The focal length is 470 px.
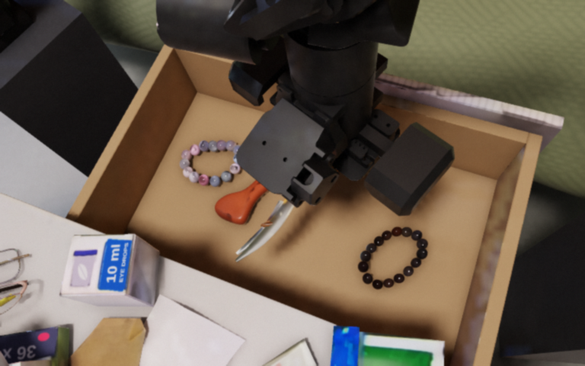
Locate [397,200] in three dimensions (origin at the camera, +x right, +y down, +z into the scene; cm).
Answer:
(7.4, 1.2, 32.7)

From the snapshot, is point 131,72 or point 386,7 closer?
point 386,7

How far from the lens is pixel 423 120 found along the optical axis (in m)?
0.483

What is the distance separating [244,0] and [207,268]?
376mm

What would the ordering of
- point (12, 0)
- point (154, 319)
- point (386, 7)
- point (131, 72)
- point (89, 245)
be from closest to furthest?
point (386, 7)
point (89, 245)
point (154, 319)
point (12, 0)
point (131, 72)

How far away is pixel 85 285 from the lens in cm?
34.4

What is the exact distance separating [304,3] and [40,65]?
0.434 meters

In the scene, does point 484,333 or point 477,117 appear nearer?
point 484,333

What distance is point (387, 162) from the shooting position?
13.05 inches

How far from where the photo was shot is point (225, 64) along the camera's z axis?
53.2cm

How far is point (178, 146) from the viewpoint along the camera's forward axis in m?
0.601

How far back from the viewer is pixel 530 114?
0.444m

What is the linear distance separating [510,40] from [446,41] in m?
0.072

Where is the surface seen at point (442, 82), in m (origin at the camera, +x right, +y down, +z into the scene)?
(0.184, -0.122, 0.569)

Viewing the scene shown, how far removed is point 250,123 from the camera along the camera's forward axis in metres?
0.602

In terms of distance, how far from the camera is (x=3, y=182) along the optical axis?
994 millimetres

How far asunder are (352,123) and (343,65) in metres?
0.073
